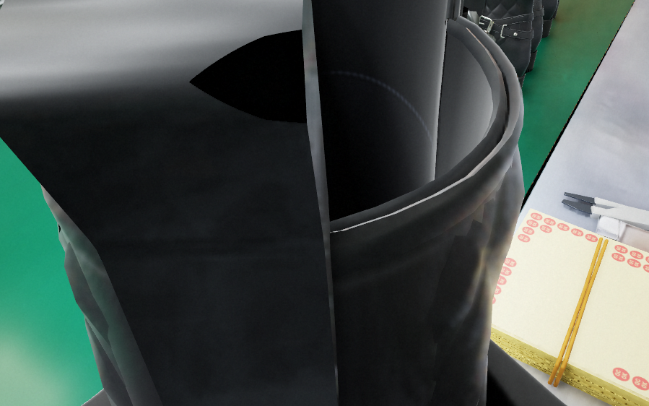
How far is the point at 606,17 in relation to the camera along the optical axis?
1.141m

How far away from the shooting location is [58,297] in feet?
1.803

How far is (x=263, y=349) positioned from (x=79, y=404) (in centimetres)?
50.3

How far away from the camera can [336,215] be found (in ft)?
0.638

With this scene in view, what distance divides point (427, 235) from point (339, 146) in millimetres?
151

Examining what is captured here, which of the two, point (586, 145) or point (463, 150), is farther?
point (586, 145)

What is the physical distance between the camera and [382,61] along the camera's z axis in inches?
6.09

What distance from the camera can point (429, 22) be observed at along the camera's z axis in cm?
12.1

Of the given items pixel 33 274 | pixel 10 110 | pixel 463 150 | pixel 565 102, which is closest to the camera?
pixel 10 110

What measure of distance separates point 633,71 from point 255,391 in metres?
1.028

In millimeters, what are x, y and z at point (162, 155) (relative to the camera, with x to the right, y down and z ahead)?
(-6, -2, 19)

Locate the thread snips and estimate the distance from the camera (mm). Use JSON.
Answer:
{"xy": [611, 211], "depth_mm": 593}

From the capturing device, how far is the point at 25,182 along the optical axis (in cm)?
70.9

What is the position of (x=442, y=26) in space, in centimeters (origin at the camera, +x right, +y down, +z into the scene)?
(2.5, -3.7, 11.0)

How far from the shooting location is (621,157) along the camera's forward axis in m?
0.691

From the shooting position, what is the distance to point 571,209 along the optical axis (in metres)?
0.612

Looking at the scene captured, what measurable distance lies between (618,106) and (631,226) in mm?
296

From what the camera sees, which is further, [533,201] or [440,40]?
[533,201]
